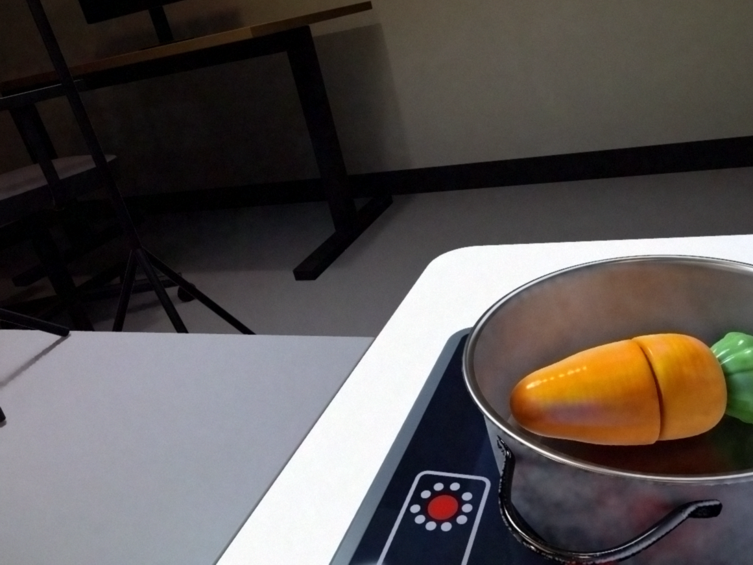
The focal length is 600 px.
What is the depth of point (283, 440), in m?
0.459
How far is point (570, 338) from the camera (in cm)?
25.3
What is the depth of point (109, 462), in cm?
47.8
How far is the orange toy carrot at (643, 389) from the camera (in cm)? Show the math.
Actual size ≈ 3.6 cm
Edge pixels: (634, 337), (653, 443)
Apparent size = √((653 − 634)² + (443 − 337)²) = 108 px
Depth = focal length × actual size ÷ apparent size = 600 × 3.6 ÷ 108 = 20.0 cm
